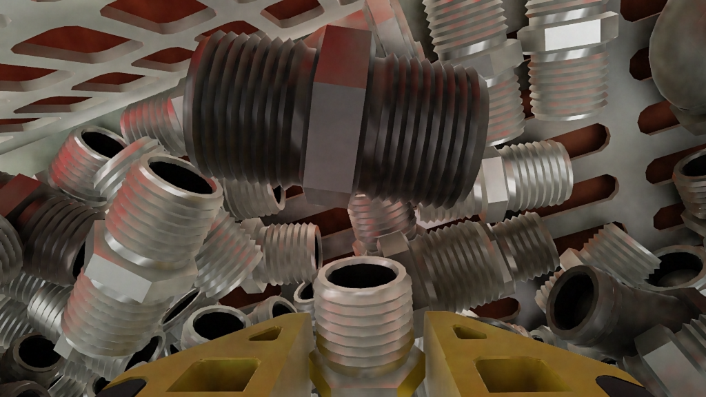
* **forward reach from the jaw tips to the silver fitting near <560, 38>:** 1.8 inches
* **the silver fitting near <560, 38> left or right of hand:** right
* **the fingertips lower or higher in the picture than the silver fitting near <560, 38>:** lower
